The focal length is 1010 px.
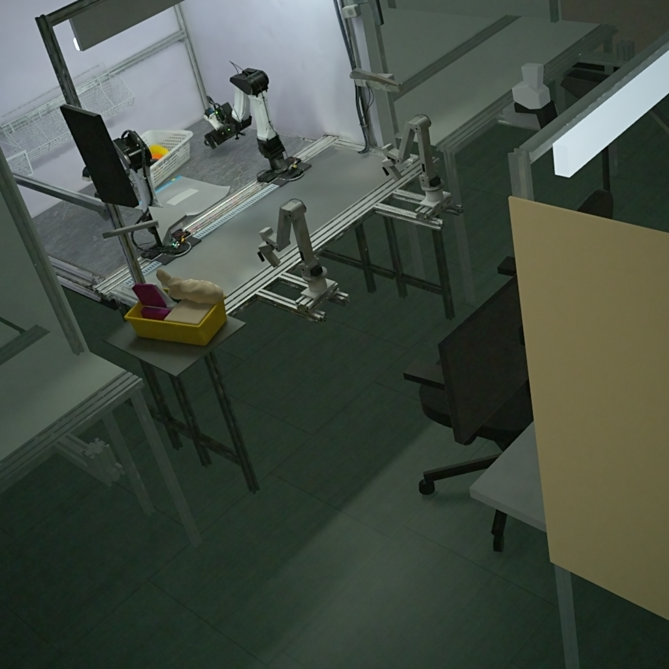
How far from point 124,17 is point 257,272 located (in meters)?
0.932

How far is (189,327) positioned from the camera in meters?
3.107

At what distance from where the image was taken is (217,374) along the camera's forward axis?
3.383 m

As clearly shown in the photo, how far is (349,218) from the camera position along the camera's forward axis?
11.907 ft

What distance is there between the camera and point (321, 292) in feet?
10.470

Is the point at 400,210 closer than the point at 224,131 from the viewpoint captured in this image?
Yes

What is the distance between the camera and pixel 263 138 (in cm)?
394.7

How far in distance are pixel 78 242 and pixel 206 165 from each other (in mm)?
661

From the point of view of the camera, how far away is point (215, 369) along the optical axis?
337.0 centimetres

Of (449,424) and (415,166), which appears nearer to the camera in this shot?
(449,424)

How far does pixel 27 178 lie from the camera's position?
352.3cm

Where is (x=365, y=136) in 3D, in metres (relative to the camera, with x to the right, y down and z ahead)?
(0.124, -0.789, 4.028)

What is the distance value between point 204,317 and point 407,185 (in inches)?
41.81

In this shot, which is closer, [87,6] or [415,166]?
[87,6]

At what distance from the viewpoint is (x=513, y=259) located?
3.324 meters

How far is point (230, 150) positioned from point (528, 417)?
1.941 meters

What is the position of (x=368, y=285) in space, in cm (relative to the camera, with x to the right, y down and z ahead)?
(15.3, -22.1, 457.4)

